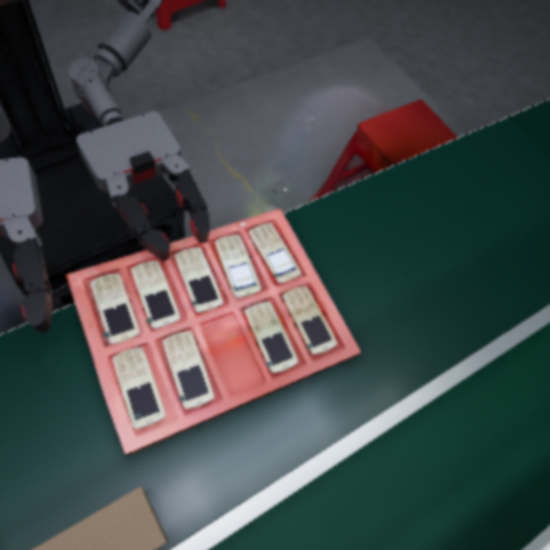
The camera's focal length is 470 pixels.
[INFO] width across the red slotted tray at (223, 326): 44.0 centimetres.
